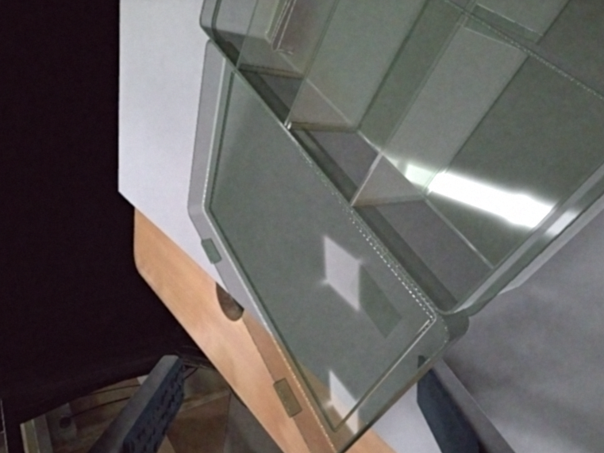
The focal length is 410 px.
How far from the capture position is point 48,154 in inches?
45.09

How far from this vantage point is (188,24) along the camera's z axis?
0.324 m

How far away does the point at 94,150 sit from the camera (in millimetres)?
1213

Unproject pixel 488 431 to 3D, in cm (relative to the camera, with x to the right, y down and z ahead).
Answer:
(5.4, 5.9, 12.0)

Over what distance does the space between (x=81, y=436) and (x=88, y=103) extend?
46.30 inches

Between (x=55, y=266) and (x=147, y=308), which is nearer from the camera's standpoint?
(x=55, y=266)

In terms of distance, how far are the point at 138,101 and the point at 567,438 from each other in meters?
0.435

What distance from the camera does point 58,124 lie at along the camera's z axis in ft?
3.779

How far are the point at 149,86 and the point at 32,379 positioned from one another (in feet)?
3.657

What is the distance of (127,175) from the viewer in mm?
478

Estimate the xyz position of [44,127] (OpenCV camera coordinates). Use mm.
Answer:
(-706, -272, 1138)

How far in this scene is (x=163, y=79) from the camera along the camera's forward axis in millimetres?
372

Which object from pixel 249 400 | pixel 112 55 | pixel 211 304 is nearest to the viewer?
pixel 249 400

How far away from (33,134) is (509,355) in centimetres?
130.2

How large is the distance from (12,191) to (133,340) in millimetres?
757

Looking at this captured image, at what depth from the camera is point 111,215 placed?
1.336 m

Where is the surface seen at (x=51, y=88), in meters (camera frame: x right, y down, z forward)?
(-0.665, -0.366, 1.100)

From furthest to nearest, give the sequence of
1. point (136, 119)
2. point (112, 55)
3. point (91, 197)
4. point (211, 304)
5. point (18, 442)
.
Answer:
point (91, 197), point (112, 55), point (18, 442), point (136, 119), point (211, 304)

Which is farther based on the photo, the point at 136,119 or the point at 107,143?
the point at 107,143

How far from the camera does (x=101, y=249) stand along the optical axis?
1.327 metres

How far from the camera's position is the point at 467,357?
6.35 inches

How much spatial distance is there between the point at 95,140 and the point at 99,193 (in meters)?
0.171
